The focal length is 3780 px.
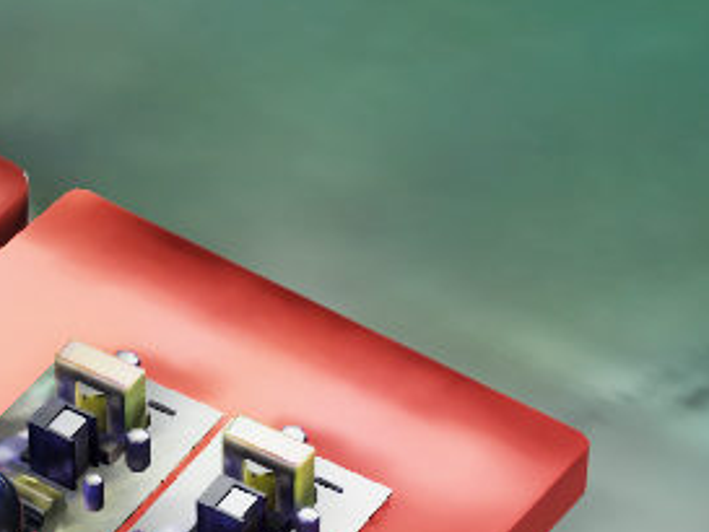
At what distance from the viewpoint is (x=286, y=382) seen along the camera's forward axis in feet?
4.174

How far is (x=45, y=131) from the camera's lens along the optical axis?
144.1 cm

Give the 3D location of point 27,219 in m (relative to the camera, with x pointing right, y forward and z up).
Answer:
(-0.121, 1.394, 0.017)

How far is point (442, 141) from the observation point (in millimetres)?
1440

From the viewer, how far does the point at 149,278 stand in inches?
51.56

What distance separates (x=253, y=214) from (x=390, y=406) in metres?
0.165

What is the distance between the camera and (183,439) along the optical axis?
1247 mm

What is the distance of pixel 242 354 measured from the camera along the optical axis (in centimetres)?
128.2

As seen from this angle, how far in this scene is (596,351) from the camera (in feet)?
4.446

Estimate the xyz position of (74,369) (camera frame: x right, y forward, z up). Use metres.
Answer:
(-0.091, 1.230, -0.034)

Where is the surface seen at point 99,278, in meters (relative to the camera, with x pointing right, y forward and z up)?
(-0.088, 1.309, -0.005)

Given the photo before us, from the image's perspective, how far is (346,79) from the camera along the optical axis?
1.467 metres

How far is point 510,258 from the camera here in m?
1.392
